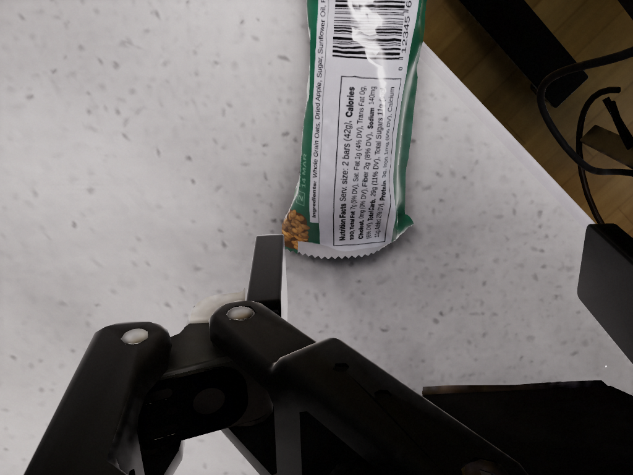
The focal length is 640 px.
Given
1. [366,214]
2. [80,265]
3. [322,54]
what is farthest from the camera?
[80,265]

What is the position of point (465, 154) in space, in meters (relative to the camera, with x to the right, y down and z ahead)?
(0.060, -0.033, 0.260)

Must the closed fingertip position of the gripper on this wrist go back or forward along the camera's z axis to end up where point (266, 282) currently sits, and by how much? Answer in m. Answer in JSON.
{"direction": "back", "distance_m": 0.039}

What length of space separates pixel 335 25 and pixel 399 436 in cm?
16.5

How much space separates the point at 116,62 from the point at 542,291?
0.202m

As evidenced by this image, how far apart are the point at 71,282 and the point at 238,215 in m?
0.077

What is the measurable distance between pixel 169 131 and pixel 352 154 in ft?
0.243

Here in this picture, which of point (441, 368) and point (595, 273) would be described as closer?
point (595, 273)

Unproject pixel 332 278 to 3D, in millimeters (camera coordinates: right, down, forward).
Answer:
(7, 18, 278)

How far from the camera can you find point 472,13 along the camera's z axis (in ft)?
3.256

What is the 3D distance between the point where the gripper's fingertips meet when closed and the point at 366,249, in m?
0.084

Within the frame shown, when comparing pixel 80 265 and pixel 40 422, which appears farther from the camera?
pixel 40 422

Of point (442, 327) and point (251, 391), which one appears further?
point (442, 327)

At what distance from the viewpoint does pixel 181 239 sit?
266 millimetres

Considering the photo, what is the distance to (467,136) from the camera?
0.844 feet

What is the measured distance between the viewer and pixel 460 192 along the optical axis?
26.6cm

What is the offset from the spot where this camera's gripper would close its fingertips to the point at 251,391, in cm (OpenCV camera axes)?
(-4.2, 2.6, -5.5)

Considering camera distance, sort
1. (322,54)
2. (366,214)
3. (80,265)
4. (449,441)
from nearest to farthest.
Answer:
(449,441)
(322,54)
(366,214)
(80,265)

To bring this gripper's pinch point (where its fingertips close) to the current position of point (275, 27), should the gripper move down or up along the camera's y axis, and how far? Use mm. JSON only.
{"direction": "up", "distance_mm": 80}

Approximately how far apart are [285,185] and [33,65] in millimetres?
104

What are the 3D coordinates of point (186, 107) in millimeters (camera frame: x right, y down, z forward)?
(-50, -50, 246)

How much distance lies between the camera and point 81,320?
0.911 feet

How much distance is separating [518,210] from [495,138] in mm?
34

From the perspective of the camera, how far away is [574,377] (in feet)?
1.004

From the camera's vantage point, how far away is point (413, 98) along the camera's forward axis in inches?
9.62

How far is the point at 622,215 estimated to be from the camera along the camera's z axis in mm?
1226

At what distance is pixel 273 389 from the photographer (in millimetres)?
102
